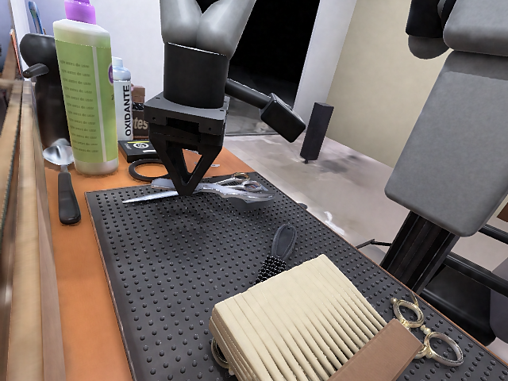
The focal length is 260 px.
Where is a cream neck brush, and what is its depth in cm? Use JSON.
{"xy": [252, 336], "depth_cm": 14.6}
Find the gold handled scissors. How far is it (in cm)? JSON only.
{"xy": [418, 312], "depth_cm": 23.6}
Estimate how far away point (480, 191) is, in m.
0.420
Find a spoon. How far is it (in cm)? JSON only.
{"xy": [57, 154], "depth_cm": 37.5}
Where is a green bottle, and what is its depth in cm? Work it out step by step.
Position in the image: (95, 124)
Edge pixels: (80, 21), (100, 176)
Apparent size = sqrt((100 - 80)^2 + (176 - 21)^2) = 156 px
Real size: about 17.5 cm
Distance from the camera = focal length * real size / apparent size = 260 * 17.5 / 156 = 29.2 cm
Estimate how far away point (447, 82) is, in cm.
43.2
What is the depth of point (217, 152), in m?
0.246
